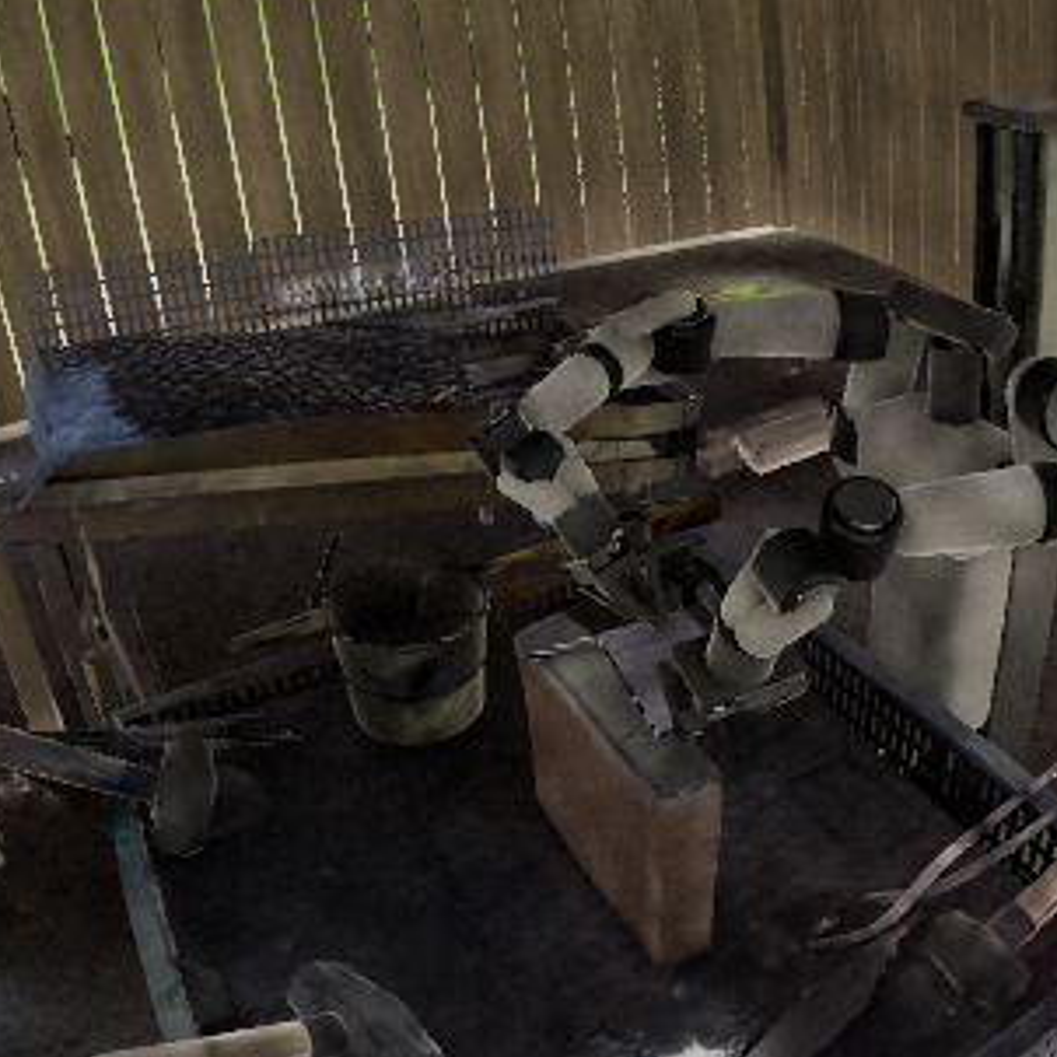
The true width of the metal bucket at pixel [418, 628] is 0.6 feet.
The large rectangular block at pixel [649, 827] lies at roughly 3.4 feet from the camera.
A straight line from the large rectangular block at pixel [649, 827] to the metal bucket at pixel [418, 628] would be 1.8 feet long.
